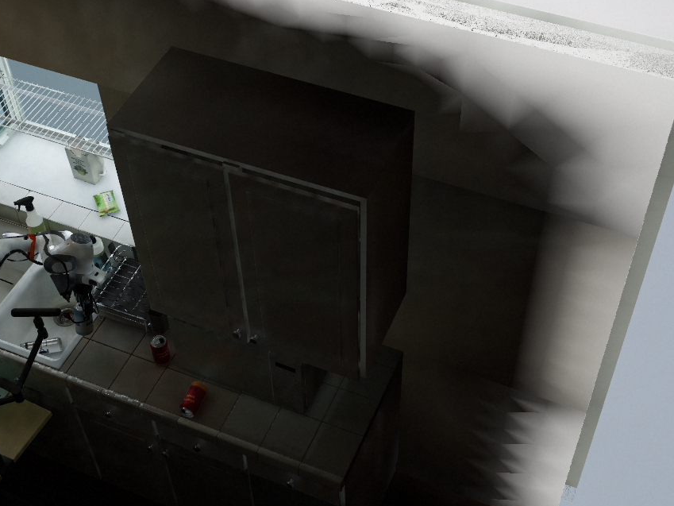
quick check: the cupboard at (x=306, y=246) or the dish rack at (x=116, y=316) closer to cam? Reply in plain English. Going with the cupboard.
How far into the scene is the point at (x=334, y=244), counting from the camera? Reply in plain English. Around 2.89 metres.
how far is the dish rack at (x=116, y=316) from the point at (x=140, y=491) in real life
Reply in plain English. It's about 0.88 metres.
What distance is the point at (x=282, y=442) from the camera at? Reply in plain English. The point at (x=282, y=442) sits about 3.67 metres away.
